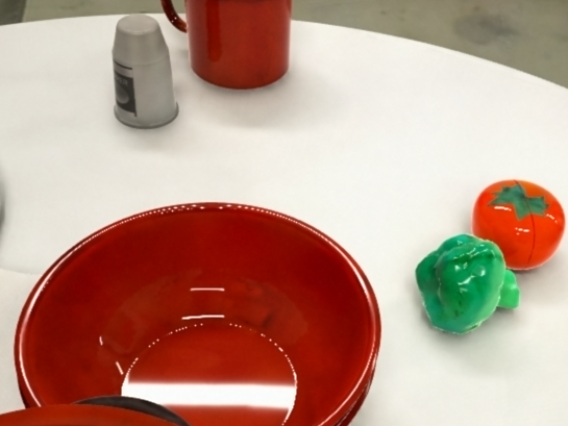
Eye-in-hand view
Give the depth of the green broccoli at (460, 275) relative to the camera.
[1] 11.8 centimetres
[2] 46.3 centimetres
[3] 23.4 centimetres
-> 2
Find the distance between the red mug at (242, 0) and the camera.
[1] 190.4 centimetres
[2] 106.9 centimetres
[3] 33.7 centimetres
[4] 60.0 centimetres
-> 4
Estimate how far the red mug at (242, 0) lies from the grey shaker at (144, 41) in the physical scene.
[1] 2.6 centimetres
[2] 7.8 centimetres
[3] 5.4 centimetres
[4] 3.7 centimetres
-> 2
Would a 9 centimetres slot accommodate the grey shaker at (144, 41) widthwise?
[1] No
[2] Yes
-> 2
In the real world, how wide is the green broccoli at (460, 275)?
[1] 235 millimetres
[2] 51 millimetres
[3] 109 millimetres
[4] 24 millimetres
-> 2
